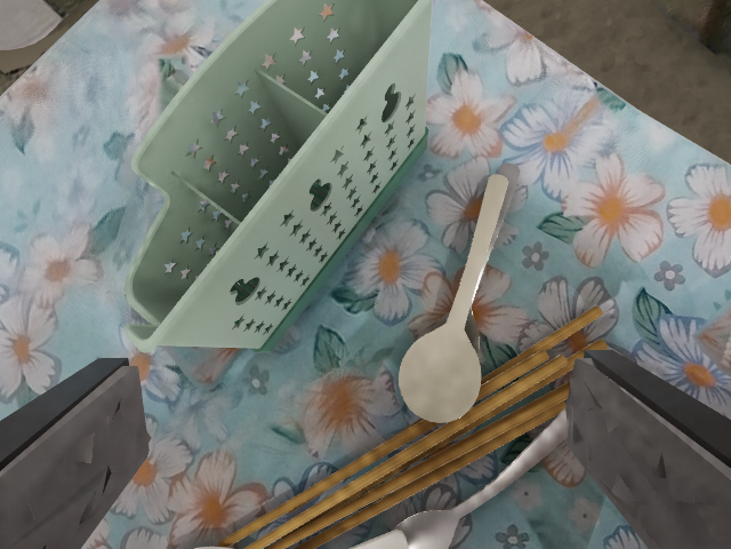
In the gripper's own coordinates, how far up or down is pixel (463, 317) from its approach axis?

2.1 inches down.

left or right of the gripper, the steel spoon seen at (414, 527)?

Right.

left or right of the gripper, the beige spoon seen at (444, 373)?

Right.

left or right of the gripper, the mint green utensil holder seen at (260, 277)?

Left.

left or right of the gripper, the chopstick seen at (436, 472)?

Right.

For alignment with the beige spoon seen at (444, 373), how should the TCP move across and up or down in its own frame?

2.3 inches to the right, then 3.6 inches down.

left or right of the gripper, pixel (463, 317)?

Right.

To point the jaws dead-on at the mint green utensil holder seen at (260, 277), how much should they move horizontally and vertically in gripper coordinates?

1.9 inches to the left, then 0.6 inches down.

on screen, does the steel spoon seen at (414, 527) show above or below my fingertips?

Below.

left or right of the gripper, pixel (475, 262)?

Right.

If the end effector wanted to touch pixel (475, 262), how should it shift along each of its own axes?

3.1 inches to the right, then 0.8 inches down, then 8.4 inches forward.

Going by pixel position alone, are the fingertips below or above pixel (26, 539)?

Above.

